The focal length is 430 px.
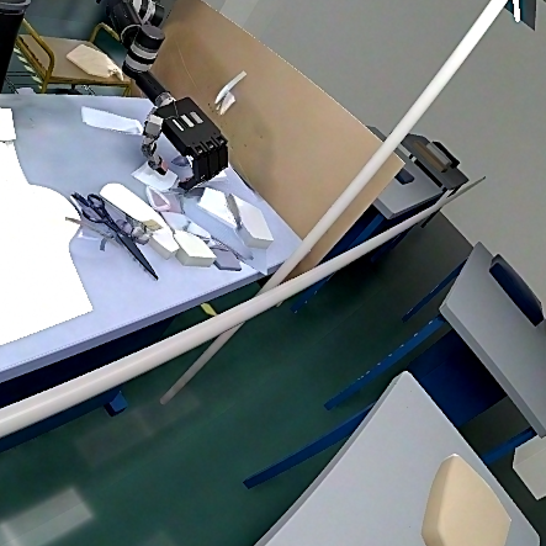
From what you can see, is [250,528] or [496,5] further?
[250,528]

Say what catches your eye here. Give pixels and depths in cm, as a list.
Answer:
- black scissors (136, 253): 79.1 cm
- long cream block (123, 202): 85.8 cm

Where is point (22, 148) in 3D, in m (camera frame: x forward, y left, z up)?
(0.797, 0.543, 0.269)

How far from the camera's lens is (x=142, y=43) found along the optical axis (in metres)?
0.880

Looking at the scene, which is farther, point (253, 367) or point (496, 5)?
point (253, 367)

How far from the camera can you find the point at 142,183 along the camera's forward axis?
96.3cm

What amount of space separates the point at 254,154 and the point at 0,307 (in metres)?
0.878

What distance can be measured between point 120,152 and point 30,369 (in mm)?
633

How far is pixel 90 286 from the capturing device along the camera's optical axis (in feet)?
2.257

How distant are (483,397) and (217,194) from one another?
1.654 meters

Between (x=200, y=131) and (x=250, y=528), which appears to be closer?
(x=200, y=131)

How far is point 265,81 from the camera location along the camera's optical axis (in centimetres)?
115.2

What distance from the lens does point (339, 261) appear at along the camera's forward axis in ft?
3.813

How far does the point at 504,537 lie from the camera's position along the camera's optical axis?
78.7 centimetres

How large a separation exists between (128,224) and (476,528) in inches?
39.17

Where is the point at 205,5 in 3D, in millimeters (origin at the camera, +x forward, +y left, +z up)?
(1188, 196, 863)

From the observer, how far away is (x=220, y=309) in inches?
79.62

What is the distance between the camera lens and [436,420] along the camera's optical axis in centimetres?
102.1
